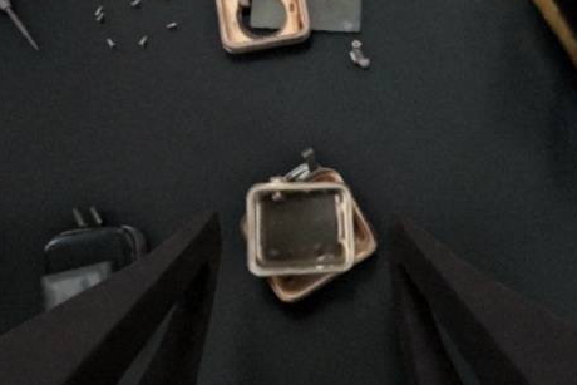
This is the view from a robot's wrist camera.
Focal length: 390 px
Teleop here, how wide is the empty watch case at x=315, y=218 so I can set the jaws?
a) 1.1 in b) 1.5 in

b)

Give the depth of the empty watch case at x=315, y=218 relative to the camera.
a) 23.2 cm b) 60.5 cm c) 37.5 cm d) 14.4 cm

d)

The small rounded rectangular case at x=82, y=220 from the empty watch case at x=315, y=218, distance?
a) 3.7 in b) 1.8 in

a)

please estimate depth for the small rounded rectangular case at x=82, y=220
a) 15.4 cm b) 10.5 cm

a)

